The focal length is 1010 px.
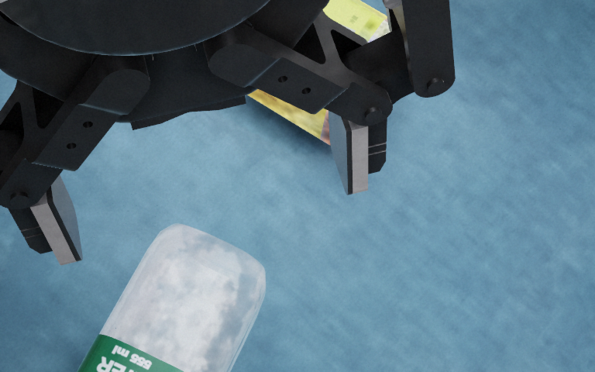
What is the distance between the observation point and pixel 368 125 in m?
0.290

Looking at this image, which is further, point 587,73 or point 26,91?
point 587,73

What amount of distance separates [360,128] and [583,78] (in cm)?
31.2

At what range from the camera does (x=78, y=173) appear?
52.2 centimetres

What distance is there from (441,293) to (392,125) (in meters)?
0.096

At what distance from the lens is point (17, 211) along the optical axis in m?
0.290

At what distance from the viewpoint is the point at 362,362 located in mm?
496

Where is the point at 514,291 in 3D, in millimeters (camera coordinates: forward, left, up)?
(515, -110, -54)

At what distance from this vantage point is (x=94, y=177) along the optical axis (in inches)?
20.56

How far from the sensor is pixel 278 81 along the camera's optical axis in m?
0.256

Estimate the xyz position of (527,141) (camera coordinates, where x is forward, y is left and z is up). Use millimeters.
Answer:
(549, -125, 24)

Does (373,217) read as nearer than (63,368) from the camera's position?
No

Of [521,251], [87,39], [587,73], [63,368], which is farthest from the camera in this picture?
[587,73]

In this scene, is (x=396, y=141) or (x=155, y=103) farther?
(x=396, y=141)

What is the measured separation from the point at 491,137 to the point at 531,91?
39mm

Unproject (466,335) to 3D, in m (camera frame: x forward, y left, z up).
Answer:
(0.505, -0.084, -0.074)

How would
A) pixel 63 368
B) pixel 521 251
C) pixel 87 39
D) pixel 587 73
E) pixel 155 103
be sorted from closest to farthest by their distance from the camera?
pixel 87 39 → pixel 155 103 → pixel 63 368 → pixel 521 251 → pixel 587 73

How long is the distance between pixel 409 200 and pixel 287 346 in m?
0.102

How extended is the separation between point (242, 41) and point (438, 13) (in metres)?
0.054

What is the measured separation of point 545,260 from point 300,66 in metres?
0.306

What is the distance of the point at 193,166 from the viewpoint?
52.9cm

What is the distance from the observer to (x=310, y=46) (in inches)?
10.75

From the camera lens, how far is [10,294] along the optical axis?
1.625 ft
